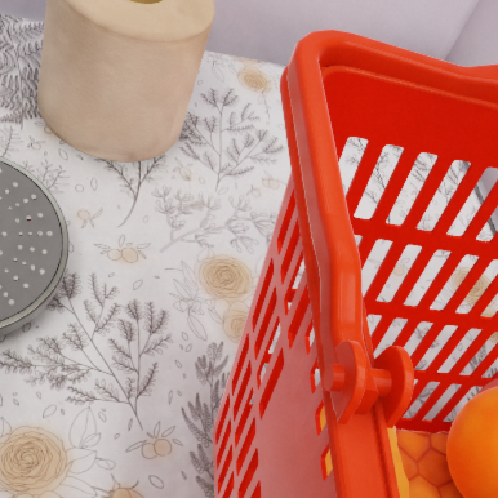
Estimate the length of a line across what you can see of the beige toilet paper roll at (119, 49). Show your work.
Physical span ≈ 10.2 cm
Opposite edges: (43, 31), (198, 69)
Apparent span = √((198 − 43)² + (69 − 31)²) = 160 px
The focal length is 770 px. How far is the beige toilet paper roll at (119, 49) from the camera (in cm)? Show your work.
Distance = focal length × physical span ÷ apparent span = 770 × 10.2 ÷ 160 = 49.1 cm
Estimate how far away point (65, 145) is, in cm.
54.3
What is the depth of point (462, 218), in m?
0.645
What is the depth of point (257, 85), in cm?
65.6
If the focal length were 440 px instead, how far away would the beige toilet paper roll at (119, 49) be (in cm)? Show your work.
Distance = focal length × physical span ÷ apparent span = 440 × 10.2 ÷ 160 = 28.1 cm
